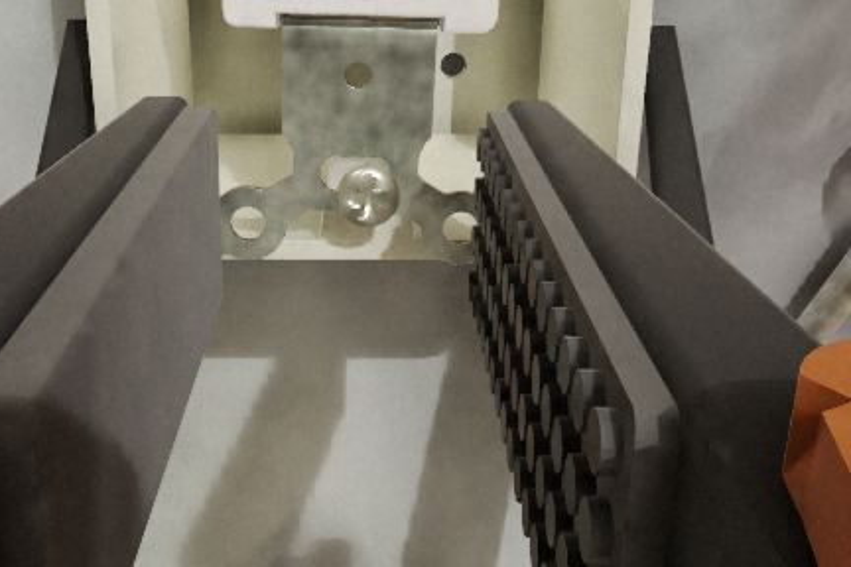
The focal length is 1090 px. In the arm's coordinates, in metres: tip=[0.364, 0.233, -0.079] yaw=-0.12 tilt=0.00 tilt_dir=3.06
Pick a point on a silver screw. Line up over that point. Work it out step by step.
Silver screw: at (363, 199)
Going straight down, the gripper lands at: (347, 187)
Gap right in the picture ~ 0.001 m
Gap up in the picture ~ -0.001 m
Picture right, in the arm's axes = (cos(yaw), sin(yaw)) = (cos(-0.12), sin(-0.12)) = (0.993, -0.120)
Picture up, in the arm's axes = (-sin(yaw), cos(yaw)) = (0.120, 0.993)
Move = gap right * picture right + gap up * picture up = 0.001 * (0.993, -0.120) + (-0.001) * (0.120, 0.993) = (0.001, -0.001) m
Goal = tip + move = (0.364, 0.233) + (0.001, -0.001) = (0.365, 0.232) m
Distance to move = sqrt(0.001**2 + (-0.001)**2) = 0.001 m
Lined up already (within 0.02 m)? 0.001 < 0.02, so yes
